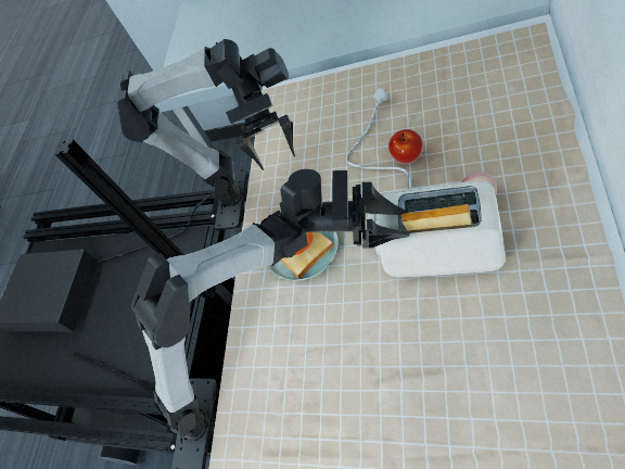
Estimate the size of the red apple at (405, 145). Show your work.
Actual size ≈ 8.1 cm
Edges: (405, 129), (405, 163)
Apparent size = 163 - 129 = 34 px
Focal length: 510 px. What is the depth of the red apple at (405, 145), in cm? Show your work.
Depth = focal length × actual size / apparent size = 510 × 8.1 / 34 = 121.5 cm
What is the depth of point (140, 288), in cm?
84.2
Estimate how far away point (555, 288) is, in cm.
96.6
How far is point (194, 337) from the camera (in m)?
1.28
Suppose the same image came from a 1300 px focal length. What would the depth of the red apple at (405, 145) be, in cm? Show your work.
Depth = focal length × actual size / apparent size = 1300 × 8.1 / 34 = 309.7 cm
